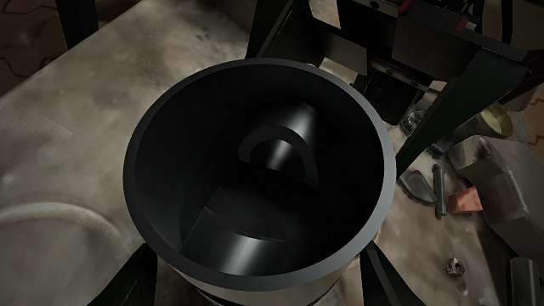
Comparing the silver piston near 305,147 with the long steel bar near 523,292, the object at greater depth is the long steel bar.
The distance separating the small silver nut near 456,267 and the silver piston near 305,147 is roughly 23.8 cm.
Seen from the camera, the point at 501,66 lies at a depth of 13.8 cm.
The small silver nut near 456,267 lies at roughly 29.6 cm from the camera.
